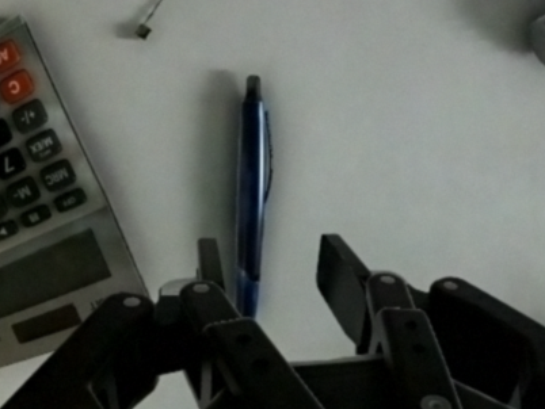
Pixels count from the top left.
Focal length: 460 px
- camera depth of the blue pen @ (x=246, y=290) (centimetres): 21
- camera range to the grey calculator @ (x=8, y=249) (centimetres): 18
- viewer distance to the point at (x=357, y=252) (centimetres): 23
